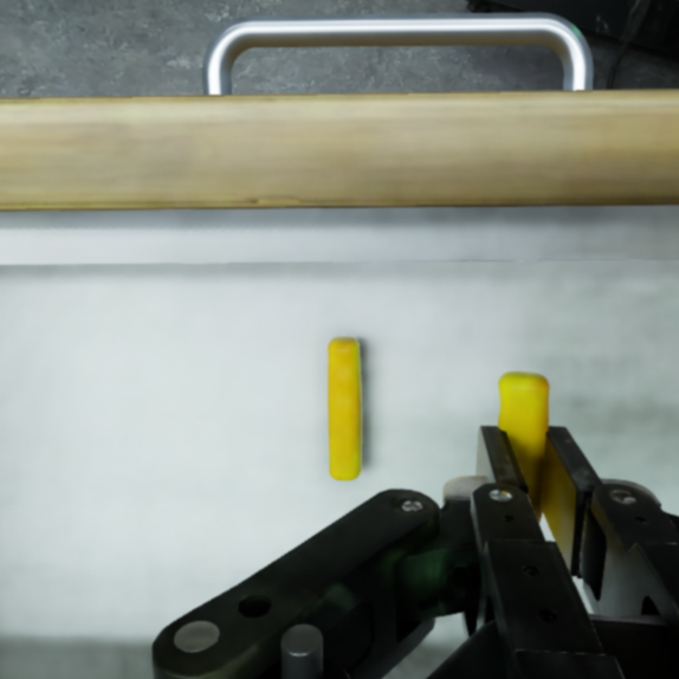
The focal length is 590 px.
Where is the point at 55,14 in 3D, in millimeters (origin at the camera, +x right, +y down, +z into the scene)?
(-425, -488, 885)

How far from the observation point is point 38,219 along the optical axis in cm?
13.2

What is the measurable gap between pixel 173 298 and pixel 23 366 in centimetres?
6.7

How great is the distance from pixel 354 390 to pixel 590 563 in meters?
0.114

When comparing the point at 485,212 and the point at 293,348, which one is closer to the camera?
the point at 485,212

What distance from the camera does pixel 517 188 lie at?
0.094 meters

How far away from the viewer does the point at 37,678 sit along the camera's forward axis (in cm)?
27.8

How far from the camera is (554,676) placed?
6.8 cm

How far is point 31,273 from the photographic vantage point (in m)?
0.233

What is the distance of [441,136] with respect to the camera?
0.304ft

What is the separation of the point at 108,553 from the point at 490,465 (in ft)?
0.622

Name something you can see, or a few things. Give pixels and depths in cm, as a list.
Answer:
- yellow french fry (338, 386): 22.0 cm

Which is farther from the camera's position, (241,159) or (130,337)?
(130,337)

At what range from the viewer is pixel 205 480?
0.248m

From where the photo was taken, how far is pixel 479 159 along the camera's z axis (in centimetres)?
9.3

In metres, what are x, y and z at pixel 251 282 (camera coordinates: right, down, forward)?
(-0.033, -0.022, 0.226)

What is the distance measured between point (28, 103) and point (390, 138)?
0.059 m

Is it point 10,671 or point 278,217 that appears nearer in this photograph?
point 278,217
